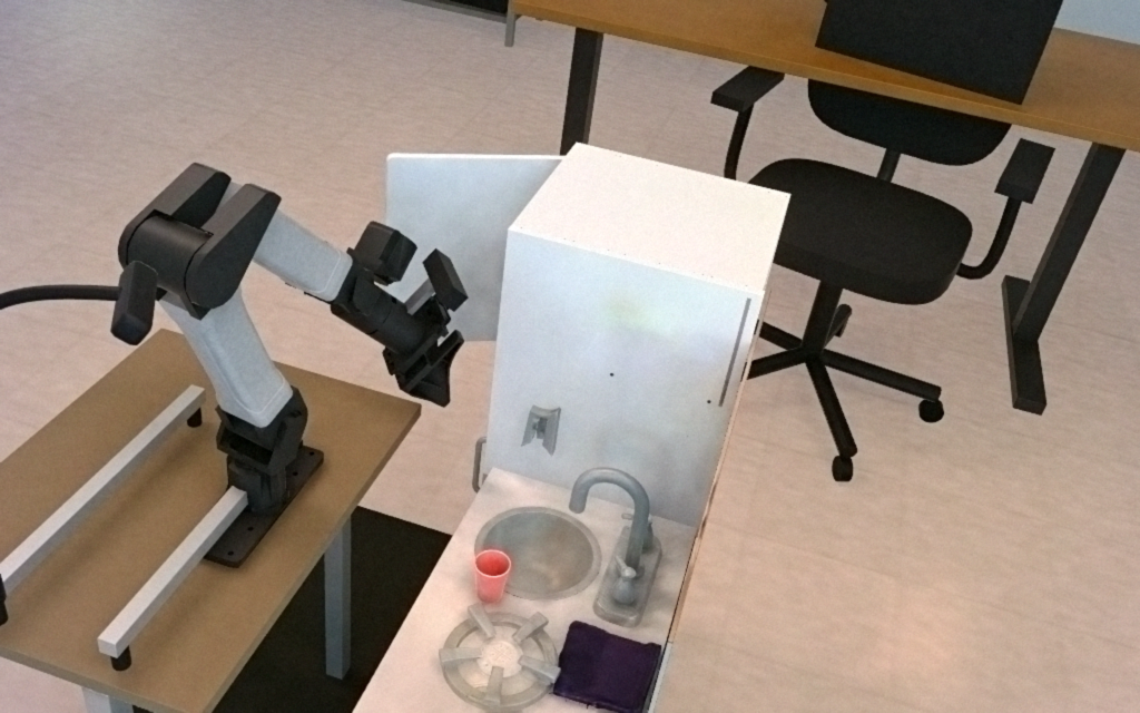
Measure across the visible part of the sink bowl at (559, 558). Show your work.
Physical span ~ 16.3 cm
Opposite edges: (474, 553), (600, 553)
Apparent span = 600 - 474 = 126 px
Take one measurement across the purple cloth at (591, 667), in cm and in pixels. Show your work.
Physical span ~ 10.8 cm
Opposite edges: (558, 658), (651, 684)
Apparent span = sqrt((651 - 558)**2 + (684 - 658)**2) = 97 px
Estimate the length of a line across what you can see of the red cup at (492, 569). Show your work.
Physical span ~ 6.2 cm
Opposite edges: (492, 550), (492, 602)
Apparent span = 602 - 550 = 52 px
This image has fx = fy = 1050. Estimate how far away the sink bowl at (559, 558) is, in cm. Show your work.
Distance from the camera = focal length * physical span / apparent span = 1050 * 16.3 / 126 = 135.8 cm
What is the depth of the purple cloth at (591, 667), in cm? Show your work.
Distance from the camera = focal length * physical span / apparent span = 1050 * 10.8 / 97 = 116.9 cm
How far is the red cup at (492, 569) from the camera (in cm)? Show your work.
Distance from the camera = focal length * physical span / apparent span = 1050 * 6.2 / 52 = 125.2 cm
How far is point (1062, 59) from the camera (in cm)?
255.6
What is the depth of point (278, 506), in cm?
118.7
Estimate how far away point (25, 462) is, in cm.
122.1
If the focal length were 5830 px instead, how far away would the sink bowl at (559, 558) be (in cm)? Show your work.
Distance from the camera = focal length * physical span / apparent span = 5830 * 16.3 / 126 = 754.2 cm
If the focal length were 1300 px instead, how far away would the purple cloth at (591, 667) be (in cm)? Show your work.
Distance from the camera = focal length * physical span / apparent span = 1300 * 10.8 / 97 = 144.7 cm
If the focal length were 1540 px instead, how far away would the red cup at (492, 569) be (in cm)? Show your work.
Distance from the camera = focal length * physical span / apparent span = 1540 * 6.2 / 52 = 183.6 cm
